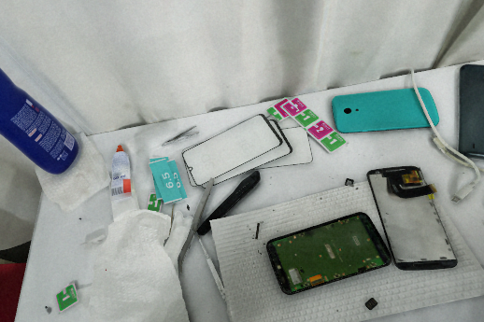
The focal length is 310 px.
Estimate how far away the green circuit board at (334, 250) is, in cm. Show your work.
Physical size ≈ 13.4 cm
Endpoints: (275, 268), (378, 237)
Size in the image = √((378 - 275)² + (268 - 237)²) = 108 px
Distance = focal length × physical size / size in the image = 310 × 13.4 / 108 = 38.5 cm
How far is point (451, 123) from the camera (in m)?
0.451
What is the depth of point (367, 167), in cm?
44.7
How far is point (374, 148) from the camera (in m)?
0.458
